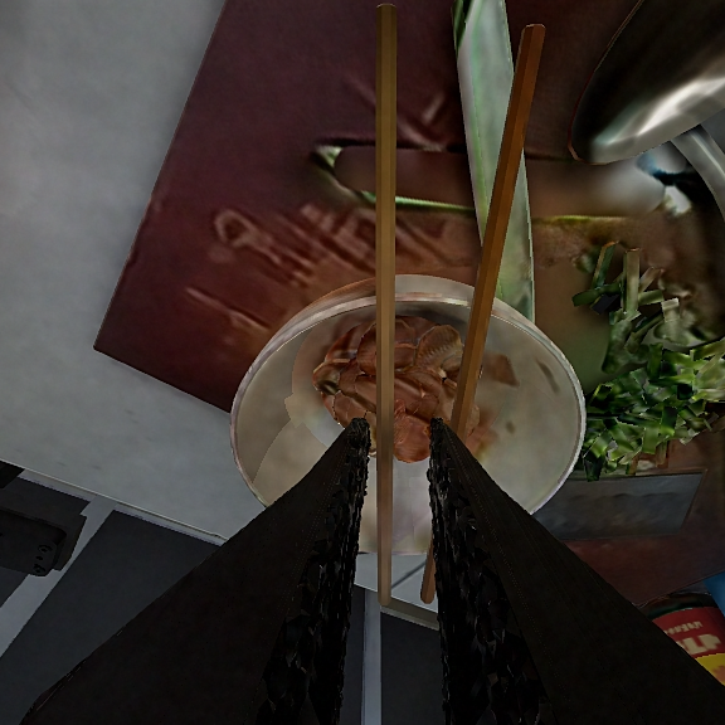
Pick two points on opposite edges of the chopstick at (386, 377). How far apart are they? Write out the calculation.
Physical span ≈ 23.0 cm
Endpoints: (386, 4), (386, 605)
Apparent span = 605 - 4 = 601 px
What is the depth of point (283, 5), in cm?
11.5
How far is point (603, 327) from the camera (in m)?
0.178
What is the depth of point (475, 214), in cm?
14.9
